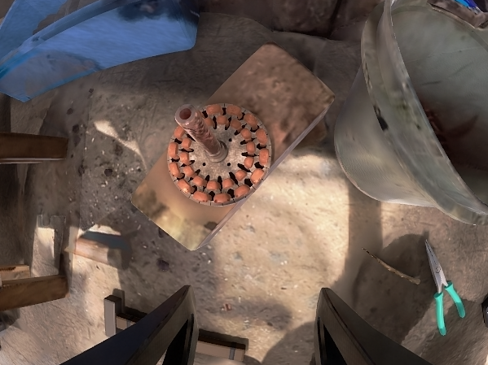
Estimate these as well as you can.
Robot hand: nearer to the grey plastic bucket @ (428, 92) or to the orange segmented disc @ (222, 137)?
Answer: The orange segmented disc is closer.
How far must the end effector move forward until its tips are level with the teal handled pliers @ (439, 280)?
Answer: That'd be 178 mm.
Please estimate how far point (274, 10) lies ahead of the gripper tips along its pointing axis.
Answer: 328 mm in the pointing direction.
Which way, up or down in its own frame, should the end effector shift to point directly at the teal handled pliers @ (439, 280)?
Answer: Go down.
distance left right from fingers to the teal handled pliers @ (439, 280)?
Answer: Roughly 319 mm right.
